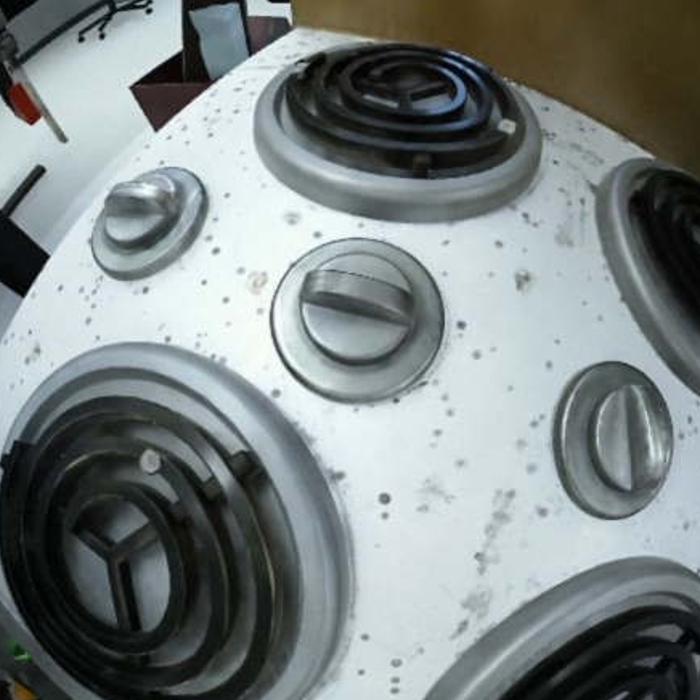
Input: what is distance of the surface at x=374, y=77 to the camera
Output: Around 13.3cm
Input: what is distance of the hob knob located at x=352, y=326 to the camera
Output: Around 10.0cm
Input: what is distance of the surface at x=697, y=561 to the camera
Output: Around 7.8cm
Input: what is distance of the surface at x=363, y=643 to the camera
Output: Around 8.1cm
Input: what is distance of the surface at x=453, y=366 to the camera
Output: Around 10.7cm
